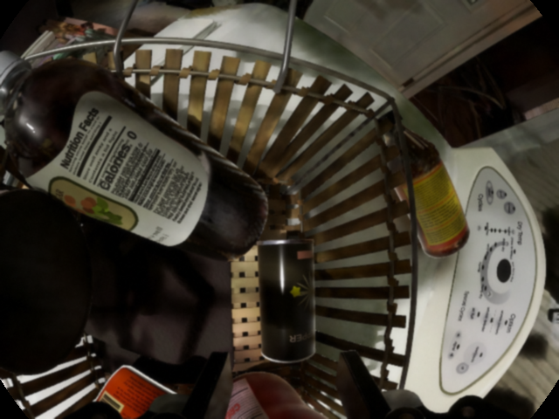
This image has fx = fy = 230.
Q: What left-right and up-down translation of the end effector aligns it with the slatted basket at (277, 160), leaving depth alone in inches? Round it. Use signs: + is left and up.
A: [0, 4]
Q: I need to center on the spot at (155, 92). Shift left or right?
A: left
Q: how far the pepper shaker from gripper fingers
Give it in inches. Round it.
A: 2
Q: Needed: the hand-frame displacement taking the fingertips to the spot at (261, 400). Give it in inches. Round it. Positive means left and up and forward.
A: [1, -2, 1]
